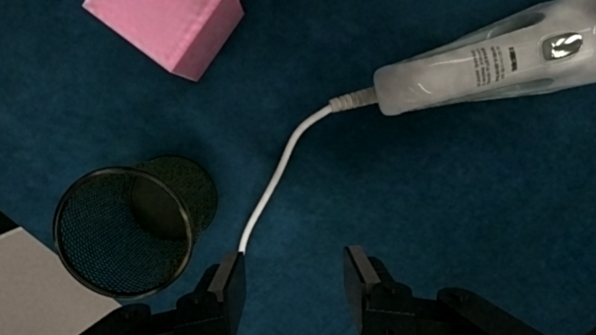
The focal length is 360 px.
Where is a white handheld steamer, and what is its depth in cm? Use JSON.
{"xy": [561, 51], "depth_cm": 21.8}
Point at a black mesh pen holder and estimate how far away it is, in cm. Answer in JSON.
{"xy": [166, 195], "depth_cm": 32.1}
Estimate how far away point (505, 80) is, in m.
0.227
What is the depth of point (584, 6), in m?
0.234
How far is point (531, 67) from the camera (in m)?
0.225
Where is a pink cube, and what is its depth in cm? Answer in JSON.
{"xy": [167, 15], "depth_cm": 23.5}
